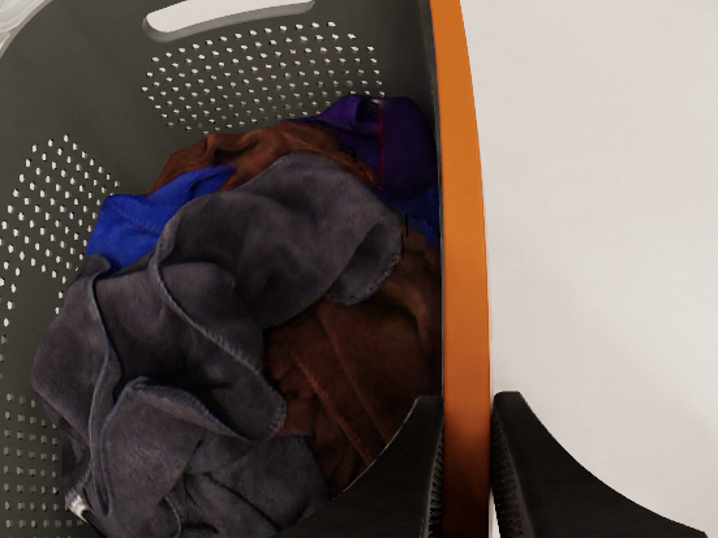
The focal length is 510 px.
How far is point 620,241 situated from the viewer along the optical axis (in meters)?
0.307

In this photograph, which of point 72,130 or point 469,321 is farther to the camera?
point 72,130

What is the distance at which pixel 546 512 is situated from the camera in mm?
61

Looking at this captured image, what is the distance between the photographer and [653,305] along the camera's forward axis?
11.25 inches

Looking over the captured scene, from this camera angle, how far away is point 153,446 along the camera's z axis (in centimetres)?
22.8

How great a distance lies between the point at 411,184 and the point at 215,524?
0.212 m

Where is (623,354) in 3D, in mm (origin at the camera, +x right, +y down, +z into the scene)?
(161, 54, 280)

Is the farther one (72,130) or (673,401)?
(72,130)

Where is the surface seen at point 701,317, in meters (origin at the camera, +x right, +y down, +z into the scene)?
(0.218, 0.032, 0.274)

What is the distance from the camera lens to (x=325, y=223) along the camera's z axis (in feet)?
0.777

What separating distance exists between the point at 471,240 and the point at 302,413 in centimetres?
14.4

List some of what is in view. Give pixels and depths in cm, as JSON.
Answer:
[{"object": "blue towel", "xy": [125, 214], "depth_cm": 28.7}, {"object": "dark grey towel", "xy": [125, 369], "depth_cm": 24.9}]

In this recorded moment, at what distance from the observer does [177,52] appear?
0.298 metres

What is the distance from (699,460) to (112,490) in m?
0.331

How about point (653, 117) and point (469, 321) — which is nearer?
point (469, 321)

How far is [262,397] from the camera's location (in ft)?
0.739

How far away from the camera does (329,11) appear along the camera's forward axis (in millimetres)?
263

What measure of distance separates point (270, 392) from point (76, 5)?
0.819 ft
